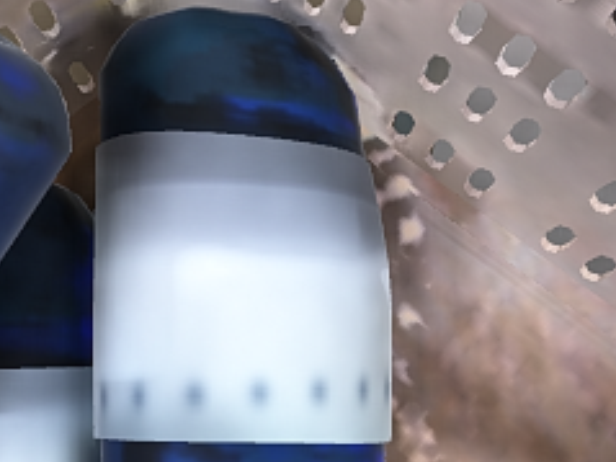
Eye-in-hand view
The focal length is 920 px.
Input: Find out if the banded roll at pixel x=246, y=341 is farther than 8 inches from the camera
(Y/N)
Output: N
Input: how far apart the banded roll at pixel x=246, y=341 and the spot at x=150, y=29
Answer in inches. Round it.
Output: Approx. 2 inches
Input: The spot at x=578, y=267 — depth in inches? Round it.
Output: Approx. 7 inches
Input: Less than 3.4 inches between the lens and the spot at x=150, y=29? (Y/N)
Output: N
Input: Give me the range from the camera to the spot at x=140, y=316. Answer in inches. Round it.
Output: Approx. 5 inches
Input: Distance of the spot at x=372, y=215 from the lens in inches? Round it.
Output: Approx. 6 inches
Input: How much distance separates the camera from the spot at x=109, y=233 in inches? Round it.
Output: Approx. 6 inches
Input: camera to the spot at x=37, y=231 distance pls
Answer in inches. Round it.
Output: Approx. 6 inches
